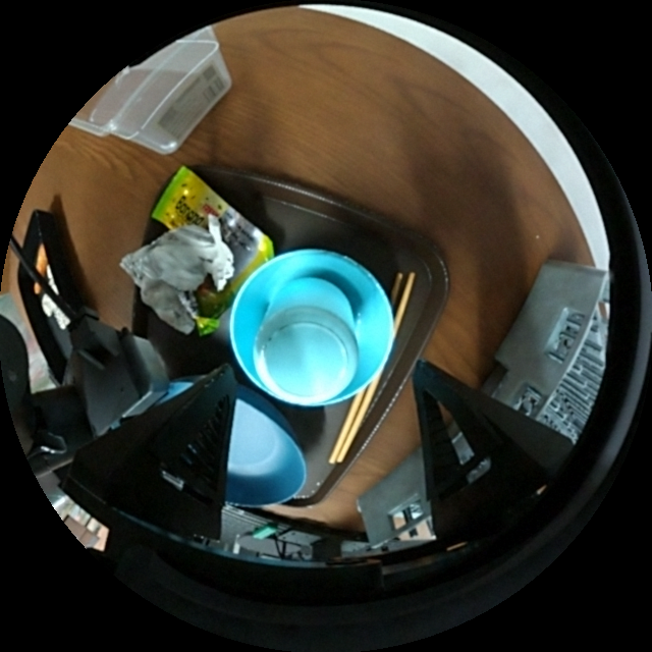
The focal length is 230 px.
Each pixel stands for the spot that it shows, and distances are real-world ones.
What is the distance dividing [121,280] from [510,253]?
459 mm

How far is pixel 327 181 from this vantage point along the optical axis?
0.172 metres

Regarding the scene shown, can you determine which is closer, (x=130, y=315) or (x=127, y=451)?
(x=127, y=451)

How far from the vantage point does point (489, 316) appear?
21.3 cm

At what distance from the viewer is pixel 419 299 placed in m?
0.201

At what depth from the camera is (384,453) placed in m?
0.266

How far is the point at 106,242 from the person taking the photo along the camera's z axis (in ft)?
0.561

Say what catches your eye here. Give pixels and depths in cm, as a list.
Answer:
- light blue cup (306, 344): 11.6 cm
- crumpled white tissue (204, 248): 14.6 cm

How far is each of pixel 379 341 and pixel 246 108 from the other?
0.265m

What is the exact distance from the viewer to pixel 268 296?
0.192 metres

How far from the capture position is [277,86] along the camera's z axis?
0.439ft

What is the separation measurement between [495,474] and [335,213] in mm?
192

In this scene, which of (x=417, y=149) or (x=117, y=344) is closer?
(x=117, y=344)

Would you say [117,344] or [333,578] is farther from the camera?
[117,344]

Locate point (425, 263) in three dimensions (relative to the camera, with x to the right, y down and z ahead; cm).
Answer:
(9.2, -5.8, 19.1)

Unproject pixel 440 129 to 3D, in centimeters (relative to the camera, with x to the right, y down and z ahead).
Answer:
(12.1, -20.7, 15.2)

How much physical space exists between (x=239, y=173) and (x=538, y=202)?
355 mm

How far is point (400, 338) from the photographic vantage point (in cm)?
21.3
